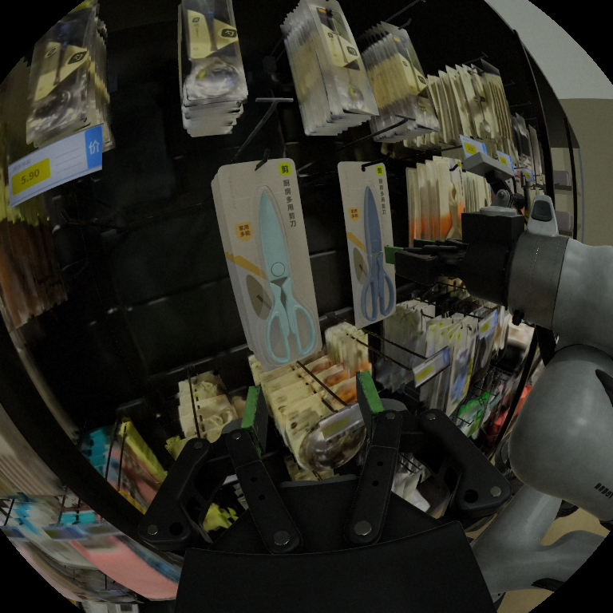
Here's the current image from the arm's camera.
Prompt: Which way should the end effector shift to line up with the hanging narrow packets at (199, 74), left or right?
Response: Left

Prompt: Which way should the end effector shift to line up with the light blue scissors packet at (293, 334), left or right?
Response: Left

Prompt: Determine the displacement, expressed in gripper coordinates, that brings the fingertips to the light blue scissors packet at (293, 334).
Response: 1.2 cm left / 5.3 cm down / 18.6 cm forward

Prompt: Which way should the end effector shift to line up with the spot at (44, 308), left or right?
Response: Left

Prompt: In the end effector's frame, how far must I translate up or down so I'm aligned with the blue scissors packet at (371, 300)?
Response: 3.5 cm down

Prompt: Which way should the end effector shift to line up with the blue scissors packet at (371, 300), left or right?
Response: Right

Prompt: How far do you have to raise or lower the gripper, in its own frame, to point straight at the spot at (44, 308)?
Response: 1.1 cm up

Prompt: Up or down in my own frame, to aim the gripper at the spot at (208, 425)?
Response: Down

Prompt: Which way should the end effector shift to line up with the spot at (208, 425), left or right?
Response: Left

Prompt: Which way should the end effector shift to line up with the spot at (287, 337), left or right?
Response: Left

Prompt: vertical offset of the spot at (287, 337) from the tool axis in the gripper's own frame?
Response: 5.5 cm down

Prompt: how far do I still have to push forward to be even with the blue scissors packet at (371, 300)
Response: ~26.8 cm

